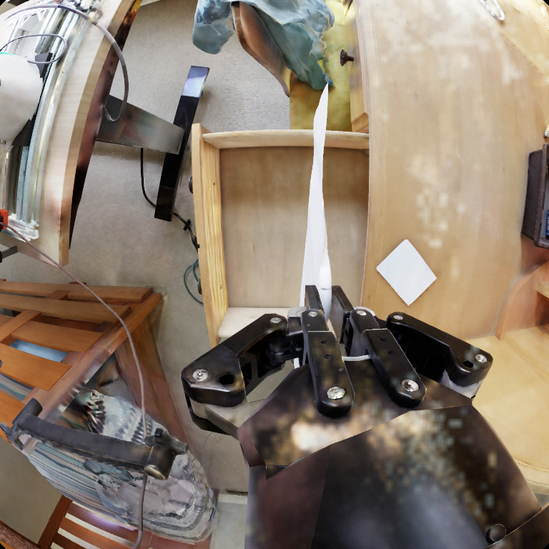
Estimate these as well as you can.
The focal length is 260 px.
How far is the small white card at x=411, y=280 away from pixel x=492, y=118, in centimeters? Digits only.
30
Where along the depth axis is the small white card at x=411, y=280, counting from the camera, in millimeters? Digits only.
345
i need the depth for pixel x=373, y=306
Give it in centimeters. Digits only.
36
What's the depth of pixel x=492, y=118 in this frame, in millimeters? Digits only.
255
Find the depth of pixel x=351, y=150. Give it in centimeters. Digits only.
43
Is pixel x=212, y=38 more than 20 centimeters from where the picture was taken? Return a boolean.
True
